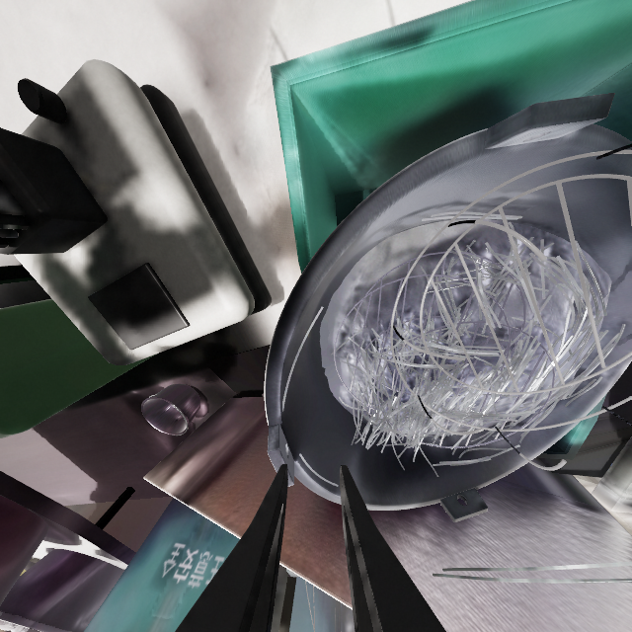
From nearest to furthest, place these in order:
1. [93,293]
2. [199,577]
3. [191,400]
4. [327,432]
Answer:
[327,432]
[93,293]
[199,577]
[191,400]

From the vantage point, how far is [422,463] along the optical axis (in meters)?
0.285

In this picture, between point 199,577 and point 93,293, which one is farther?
point 199,577

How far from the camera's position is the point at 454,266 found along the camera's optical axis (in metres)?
0.211

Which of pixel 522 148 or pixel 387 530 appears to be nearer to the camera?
pixel 522 148

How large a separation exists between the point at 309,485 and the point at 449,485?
21.8 centimetres

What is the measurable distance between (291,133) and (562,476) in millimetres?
654

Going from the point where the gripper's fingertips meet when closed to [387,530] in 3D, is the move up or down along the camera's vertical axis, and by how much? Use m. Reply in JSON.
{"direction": "down", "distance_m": 0.228}

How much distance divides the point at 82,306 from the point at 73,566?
2.589 feet

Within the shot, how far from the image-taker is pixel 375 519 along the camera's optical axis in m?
0.285

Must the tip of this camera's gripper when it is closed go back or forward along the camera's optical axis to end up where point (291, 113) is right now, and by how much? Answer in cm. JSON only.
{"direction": "forward", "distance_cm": 6.6}

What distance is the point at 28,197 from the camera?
273 mm

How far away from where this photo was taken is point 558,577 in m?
0.216

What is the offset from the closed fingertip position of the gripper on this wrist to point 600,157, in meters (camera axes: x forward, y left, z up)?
(0.020, -0.190, 0.191)

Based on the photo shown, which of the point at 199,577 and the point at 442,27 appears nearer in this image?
the point at 442,27

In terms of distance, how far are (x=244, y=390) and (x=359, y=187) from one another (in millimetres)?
764

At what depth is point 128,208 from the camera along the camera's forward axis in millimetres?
343

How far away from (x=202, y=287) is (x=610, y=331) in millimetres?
600

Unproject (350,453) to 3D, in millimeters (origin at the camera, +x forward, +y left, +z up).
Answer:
(261, -48, -194)

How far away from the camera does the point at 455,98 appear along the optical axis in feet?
0.657

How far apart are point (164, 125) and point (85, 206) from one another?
213 mm

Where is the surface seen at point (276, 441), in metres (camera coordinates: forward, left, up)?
(0.149, 0.031, -0.101)

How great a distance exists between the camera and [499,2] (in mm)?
131

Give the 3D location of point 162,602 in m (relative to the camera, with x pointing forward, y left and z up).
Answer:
(0.445, 0.368, -0.688)

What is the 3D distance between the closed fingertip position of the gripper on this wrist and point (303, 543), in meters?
0.291

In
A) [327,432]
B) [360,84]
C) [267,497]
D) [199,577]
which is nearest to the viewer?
[267,497]

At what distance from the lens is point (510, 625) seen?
188 millimetres
